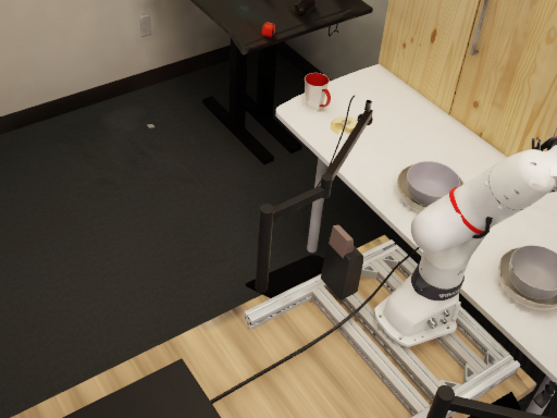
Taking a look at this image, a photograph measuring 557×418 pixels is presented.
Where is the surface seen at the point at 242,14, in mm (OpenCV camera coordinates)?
(-149, -797, 2959)

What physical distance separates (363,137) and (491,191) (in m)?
1.09

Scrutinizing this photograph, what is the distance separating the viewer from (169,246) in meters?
3.09

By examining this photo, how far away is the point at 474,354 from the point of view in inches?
71.42

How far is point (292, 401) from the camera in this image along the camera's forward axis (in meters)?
1.73

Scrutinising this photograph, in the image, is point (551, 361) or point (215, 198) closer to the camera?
point (551, 361)

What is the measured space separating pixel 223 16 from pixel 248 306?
4.784 ft

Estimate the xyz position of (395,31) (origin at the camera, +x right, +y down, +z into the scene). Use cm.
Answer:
(44.2, -67.2, 272.6)

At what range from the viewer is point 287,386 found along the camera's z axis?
1759mm

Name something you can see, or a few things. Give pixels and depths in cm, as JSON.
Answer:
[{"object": "grey bowl", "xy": [528, 278], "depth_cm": 209.7}, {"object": "white mug", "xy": [317, 91], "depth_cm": 256.9}]

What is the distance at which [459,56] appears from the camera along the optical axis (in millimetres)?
2503

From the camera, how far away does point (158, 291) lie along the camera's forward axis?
2910 millimetres

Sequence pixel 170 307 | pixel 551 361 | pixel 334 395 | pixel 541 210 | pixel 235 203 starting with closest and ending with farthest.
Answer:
pixel 334 395 < pixel 551 361 < pixel 541 210 < pixel 170 307 < pixel 235 203

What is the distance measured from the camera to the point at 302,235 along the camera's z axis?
3178mm

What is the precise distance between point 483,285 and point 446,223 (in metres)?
0.58

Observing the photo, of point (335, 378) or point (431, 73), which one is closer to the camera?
point (335, 378)

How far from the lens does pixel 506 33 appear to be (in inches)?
90.65

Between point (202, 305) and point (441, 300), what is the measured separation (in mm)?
1307
